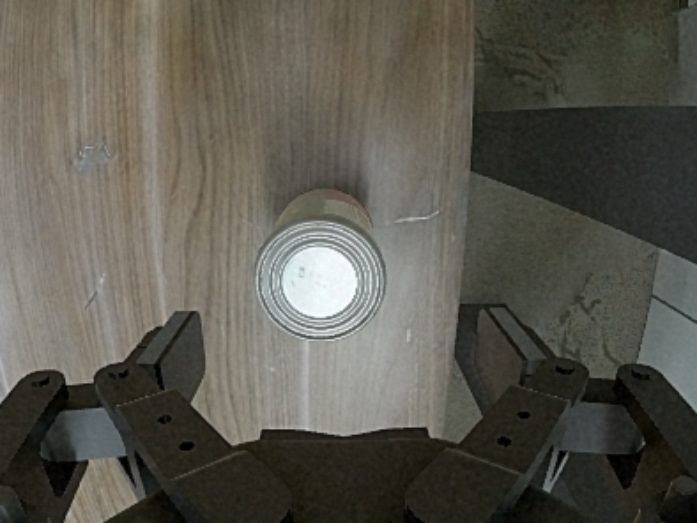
> Quick one: the soup can at column 299, row 267 or the spot at column 89, row 149, which is farther out from the camera? Answer in a sentence.
The spot at column 89, row 149, it's more distant.
> Would you say the spot at column 524, row 308 or the spot at column 84, row 232 is farther from the camera? Answer in a sentence.
The spot at column 524, row 308 sits farther back.
> Which is closest to the camera between the spot at column 634, row 50 and the spot at column 191, row 348? Tell me briefly.
The spot at column 191, row 348, I think.
> If you measured straight from the soup can at column 299, row 267 to the spot at column 634, row 50 with a ruler, what would you get? Tell me briefly.
Roughly 132.2 centimetres in a straight line.
> distance camera the spot at column 377, row 255
Answer in a sentence.
Its depth is about 22.7 centimetres.
> Find the distance between the spot at column 696, row 260 and the camera. Answer in a sentence.
I'd estimate 35.6 centimetres.
